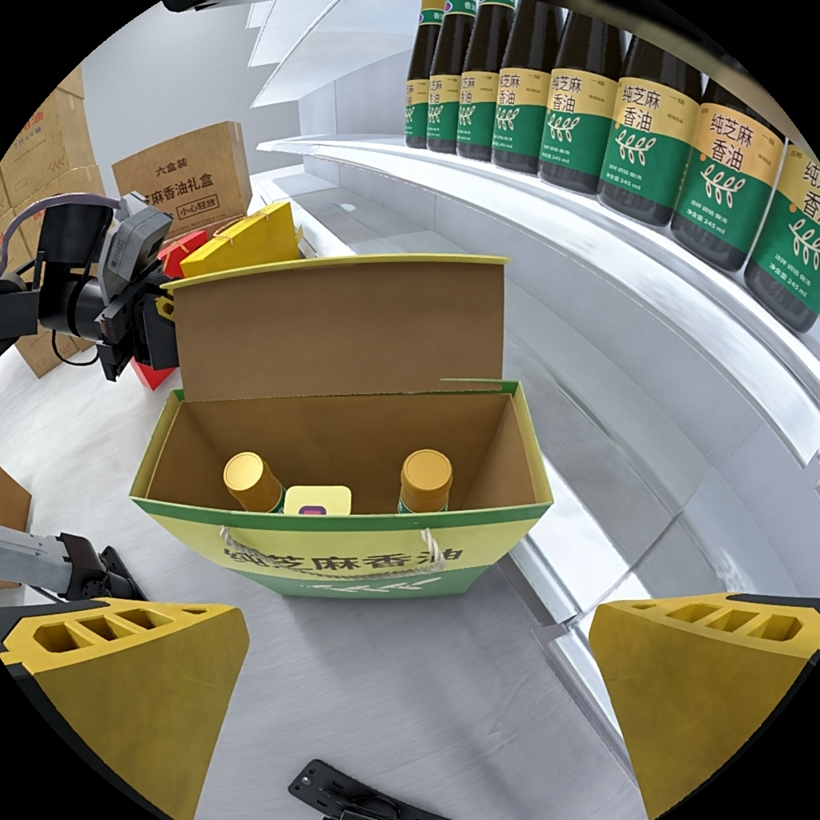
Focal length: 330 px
how far to the point at [703, 336] from gripper tips in each direction Answer: In the end effector's own frame, reaching the point at [703, 336] takes a move of 15.6 centimeters to the right, 9.2 centimeters up and 6.4 centimeters forward.
The yellow green container at pixel [452, 557] vs. the point at [392, 530] — which is nearer the gripper? Answer: Between the yellow green container at pixel [452, 557] and the point at [392, 530], my fingertips are closest to the point at [392, 530].
if the hand moves 26 centimeters straight ahead, does it still fall short of the point at [489, 420] Answer: no
How far does the point at [489, 420] sit to either side of the jaws? Answer: With respect to the gripper tips, the lateral displacement of the point at [489, 420] is 5.8 centimeters to the right.
